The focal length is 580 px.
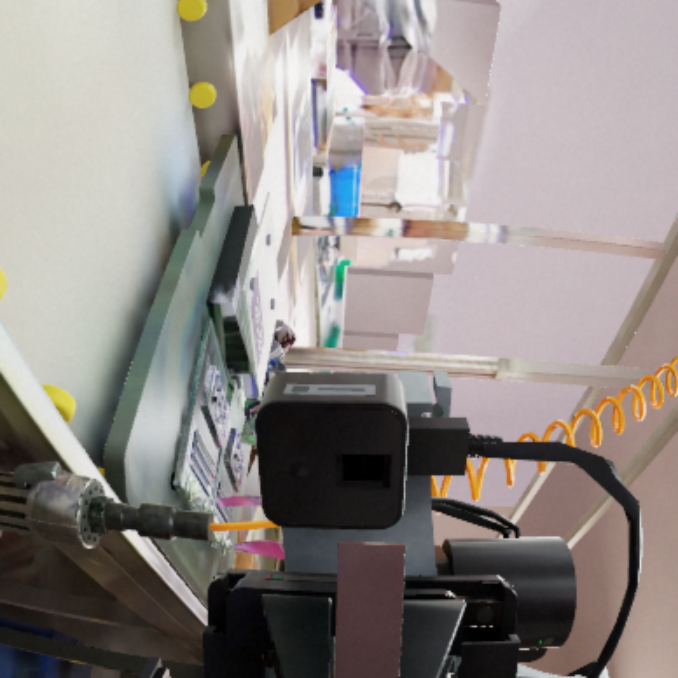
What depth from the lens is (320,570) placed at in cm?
18.7

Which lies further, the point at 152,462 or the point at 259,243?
the point at 259,243

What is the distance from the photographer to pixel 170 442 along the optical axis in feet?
2.024

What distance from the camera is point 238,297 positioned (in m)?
0.784

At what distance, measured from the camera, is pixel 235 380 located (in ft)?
2.789

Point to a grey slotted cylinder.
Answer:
(28, 504)

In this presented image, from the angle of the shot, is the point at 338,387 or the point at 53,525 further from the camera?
the point at 53,525

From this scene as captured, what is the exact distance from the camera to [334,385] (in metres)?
0.162

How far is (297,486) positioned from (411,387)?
0.174 feet

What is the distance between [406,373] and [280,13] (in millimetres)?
977

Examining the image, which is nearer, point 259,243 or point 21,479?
point 21,479

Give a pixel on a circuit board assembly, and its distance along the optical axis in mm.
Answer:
[198, 430], 660 mm

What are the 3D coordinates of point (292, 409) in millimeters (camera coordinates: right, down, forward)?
(-12, 19, 152)

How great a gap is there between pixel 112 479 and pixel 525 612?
0.386 m

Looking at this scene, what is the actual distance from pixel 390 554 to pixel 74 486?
0.316m

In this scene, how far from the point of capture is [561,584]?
9.07 inches

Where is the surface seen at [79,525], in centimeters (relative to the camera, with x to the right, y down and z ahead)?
(-16.6, 11.5, 32.9)

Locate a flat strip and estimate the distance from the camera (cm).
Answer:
(367,596), 8.7 cm

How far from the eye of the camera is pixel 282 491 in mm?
160

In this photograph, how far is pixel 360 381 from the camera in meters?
0.165
